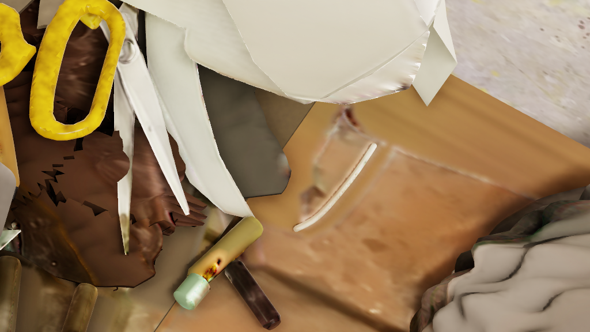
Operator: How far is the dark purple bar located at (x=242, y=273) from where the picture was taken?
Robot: 103.3 cm from the camera.
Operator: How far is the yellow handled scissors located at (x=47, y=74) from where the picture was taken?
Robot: Maybe 101.7 cm.
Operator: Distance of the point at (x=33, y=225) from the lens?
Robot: Close to 103.1 cm.
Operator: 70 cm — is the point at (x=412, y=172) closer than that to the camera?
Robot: No
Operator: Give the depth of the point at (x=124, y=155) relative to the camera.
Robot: I'd estimate 103.3 cm.
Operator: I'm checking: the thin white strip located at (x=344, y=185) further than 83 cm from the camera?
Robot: Yes
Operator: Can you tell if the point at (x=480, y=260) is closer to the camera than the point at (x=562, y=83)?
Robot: Yes
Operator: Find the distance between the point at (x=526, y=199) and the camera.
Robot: Maybe 108.9 cm.
